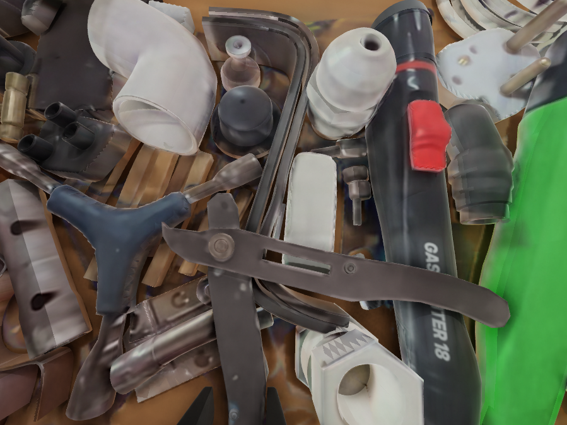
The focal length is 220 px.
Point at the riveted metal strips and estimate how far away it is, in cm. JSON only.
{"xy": [227, 270], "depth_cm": 7.9}
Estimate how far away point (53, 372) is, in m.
0.087
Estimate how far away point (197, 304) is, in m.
0.100
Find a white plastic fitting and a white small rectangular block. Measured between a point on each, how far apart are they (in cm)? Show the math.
White plastic fitting: pixel (362, 82), depth ~ 7.8 cm
White small rectangular block: pixel (316, 200), depth ~ 9.2 cm
Offset across the image ~ 4.3 cm
Depth offset = 9.2 - 7.8 = 1.4 cm
Straight-line distance = sqrt(offset across the image**2 + depth offset**2) = sqrt(4.3**2 + 1.4**2) = 4.5 cm
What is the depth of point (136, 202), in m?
0.107
